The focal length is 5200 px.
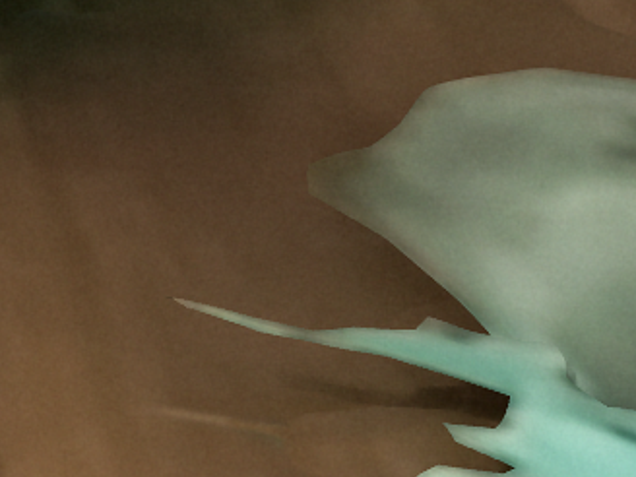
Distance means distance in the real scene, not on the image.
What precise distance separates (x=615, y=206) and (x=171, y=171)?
0.220ft

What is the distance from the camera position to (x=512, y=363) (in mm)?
516

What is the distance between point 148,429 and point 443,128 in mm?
46

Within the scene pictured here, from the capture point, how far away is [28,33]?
606mm

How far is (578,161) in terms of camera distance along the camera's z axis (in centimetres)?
52.8

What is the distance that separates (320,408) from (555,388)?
2.5 centimetres

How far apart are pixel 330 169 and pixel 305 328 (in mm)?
17

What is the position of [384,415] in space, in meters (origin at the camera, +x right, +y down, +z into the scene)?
(0.007, 0.018, 0.521)

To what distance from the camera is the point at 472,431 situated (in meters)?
0.505

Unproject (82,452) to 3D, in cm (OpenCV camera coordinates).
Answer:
(-2.3, 2.1, 51.4)

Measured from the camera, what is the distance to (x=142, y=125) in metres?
0.583

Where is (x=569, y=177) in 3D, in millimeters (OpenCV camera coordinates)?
(25, -6, 527)

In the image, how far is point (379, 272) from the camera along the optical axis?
550mm

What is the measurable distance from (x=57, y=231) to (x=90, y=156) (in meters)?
0.019

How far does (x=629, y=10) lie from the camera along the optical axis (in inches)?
24.10

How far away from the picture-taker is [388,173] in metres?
0.532

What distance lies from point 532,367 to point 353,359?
24 millimetres

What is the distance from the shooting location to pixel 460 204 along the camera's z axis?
1.731ft
